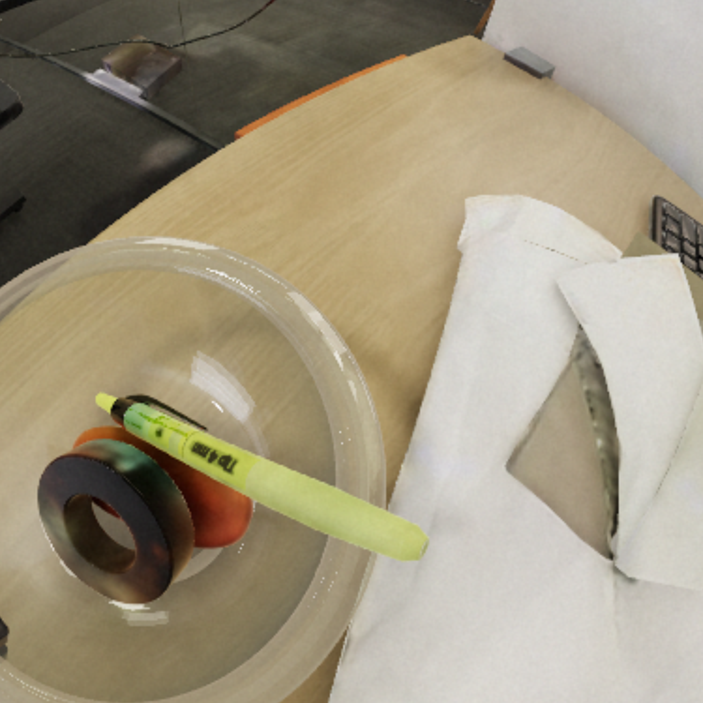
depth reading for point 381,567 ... 6.3 inches
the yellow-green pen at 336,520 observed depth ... 4.1 inches
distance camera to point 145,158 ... 48.4 inches
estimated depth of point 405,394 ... 8.9 inches
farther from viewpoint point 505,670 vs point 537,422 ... point 537,422
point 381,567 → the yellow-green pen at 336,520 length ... 2.9 inches
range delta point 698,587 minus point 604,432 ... -3.6 inches
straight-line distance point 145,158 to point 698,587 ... 60.9 inches
